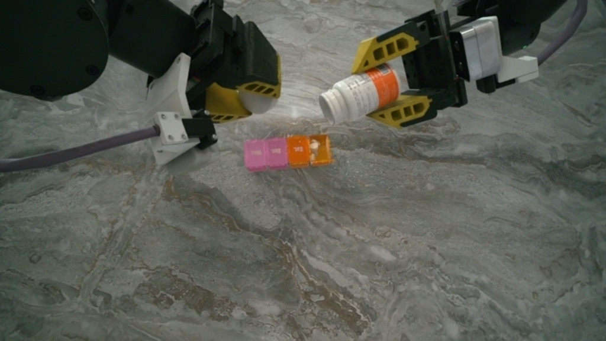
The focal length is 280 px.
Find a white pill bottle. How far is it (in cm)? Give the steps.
Pixel: (351, 90)
Edge pixels: (322, 112), (398, 76)
Apparent size = √((398 − 322)² + (112 − 76)²) = 84 px
Real size ≈ 8.6 cm
Depth = focal length × real size / apparent size = 280 × 8.6 / 84 = 28.7 cm
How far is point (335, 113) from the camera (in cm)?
28.6
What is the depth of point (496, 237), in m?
0.360
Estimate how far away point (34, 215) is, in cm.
37.2
